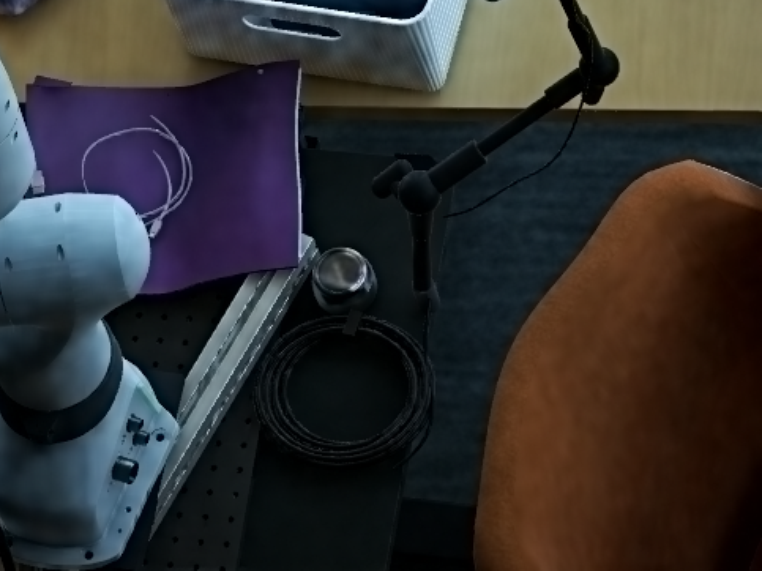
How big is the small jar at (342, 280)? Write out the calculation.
True size ≈ 6.4 cm
Edge pixels: (310, 280), (376, 280)
Size in pixels = 376 − 310 = 66 px
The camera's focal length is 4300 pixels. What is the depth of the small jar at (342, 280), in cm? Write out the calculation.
Depth = focal length × true size / size in pixels = 4300 × 6.4 / 66 = 417.0 cm
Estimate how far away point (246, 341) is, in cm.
412.3
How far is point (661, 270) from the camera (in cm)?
417.3
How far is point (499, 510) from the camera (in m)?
4.009
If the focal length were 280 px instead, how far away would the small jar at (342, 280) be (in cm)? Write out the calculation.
Depth = focal length × true size / size in pixels = 280 × 6.4 / 66 = 27.2 cm
